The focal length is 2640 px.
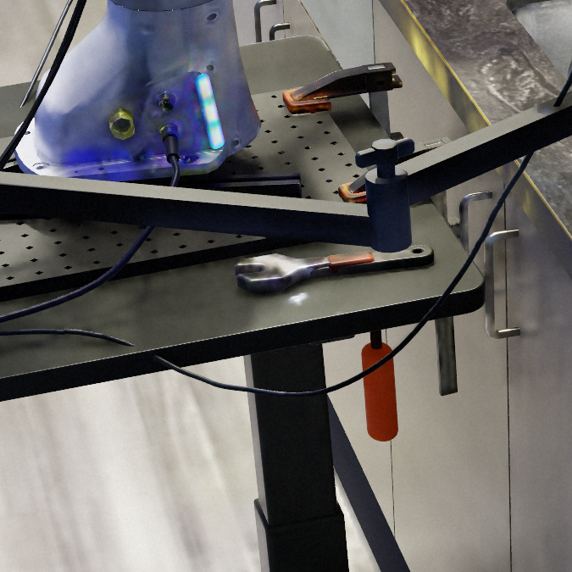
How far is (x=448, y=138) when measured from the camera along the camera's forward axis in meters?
2.36

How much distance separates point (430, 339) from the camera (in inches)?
105.68

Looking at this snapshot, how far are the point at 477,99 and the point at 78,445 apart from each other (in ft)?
4.44

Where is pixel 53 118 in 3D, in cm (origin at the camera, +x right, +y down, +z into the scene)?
(-20.4, -14.8, 232.8)

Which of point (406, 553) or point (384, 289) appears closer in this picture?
point (384, 289)

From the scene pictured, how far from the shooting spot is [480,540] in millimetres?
2593

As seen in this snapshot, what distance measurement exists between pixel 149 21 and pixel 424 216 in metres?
0.29

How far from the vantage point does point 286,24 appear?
10.534ft

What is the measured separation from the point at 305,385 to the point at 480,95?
36.6 centimetres

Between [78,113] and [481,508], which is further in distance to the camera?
[481,508]

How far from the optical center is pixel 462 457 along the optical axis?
261.9 cm

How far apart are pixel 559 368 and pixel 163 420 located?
1435mm

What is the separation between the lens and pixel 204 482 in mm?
3428

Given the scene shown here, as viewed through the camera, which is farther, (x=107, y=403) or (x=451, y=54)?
(x=107, y=403)

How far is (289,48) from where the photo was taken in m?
2.69

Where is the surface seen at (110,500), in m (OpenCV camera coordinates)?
(-0.227, 0.277, 3.407)

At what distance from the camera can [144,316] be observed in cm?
220.5
